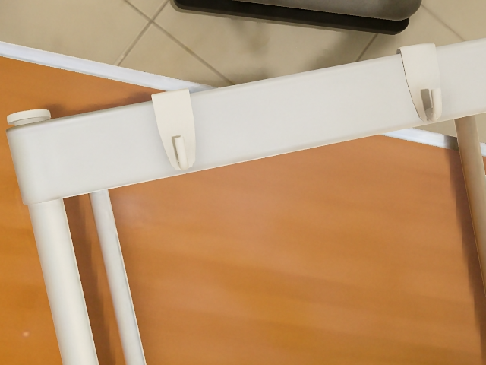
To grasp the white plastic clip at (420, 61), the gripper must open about 1.6cm.
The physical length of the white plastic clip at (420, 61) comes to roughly 3.6cm.
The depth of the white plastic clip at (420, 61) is 26.2cm.
